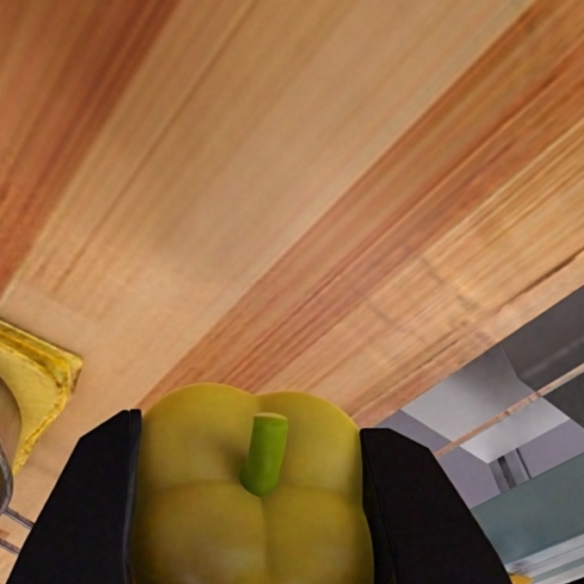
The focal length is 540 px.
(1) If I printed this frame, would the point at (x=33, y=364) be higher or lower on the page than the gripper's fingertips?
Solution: Higher.
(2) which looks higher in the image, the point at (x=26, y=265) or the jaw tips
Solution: The point at (x=26, y=265).
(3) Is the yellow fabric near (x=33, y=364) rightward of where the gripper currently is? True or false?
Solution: False.
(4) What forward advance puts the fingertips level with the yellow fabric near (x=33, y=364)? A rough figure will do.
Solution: 0.07 metres.
